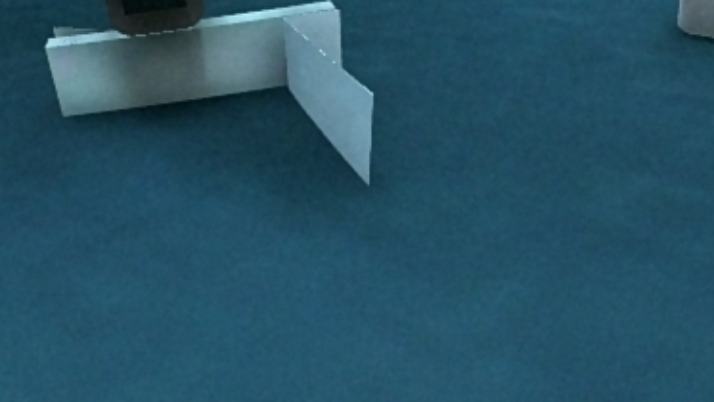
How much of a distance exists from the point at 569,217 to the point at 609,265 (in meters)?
0.014

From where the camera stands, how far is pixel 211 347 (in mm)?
100

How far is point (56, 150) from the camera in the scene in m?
0.158

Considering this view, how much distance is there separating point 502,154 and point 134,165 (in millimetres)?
79

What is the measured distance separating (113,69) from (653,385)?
13.8 cm

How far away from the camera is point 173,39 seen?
171 millimetres

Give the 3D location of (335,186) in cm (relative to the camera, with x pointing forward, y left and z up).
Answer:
(14.0, 0.5, 0.3)

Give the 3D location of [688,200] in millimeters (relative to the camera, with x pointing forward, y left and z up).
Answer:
(133, -58, 0)

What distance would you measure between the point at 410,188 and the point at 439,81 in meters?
0.057

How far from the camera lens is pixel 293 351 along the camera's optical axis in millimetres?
100

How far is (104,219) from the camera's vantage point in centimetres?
13.1

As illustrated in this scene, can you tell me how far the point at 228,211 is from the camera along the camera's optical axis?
13.3cm

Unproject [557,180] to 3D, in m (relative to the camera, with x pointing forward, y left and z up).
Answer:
(0.140, -0.038, 0.004)

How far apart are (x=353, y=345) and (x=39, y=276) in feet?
0.188

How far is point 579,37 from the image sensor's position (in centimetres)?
21.1

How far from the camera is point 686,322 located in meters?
0.105

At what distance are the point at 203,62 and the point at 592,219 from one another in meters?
0.102

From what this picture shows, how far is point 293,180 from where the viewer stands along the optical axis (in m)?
0.143
